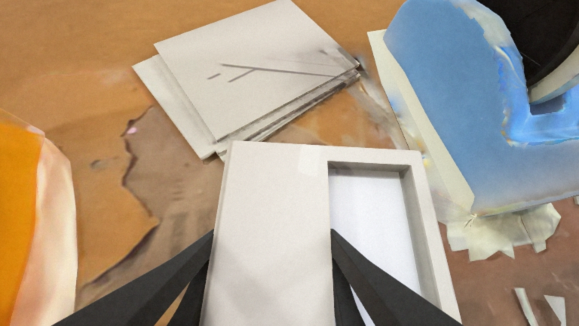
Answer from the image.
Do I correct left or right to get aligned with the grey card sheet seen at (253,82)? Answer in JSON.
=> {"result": "left"}
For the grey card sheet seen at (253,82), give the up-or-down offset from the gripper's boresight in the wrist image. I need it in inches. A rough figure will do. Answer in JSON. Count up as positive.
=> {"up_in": 3}
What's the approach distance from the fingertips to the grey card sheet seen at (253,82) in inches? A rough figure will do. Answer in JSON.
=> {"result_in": 4}
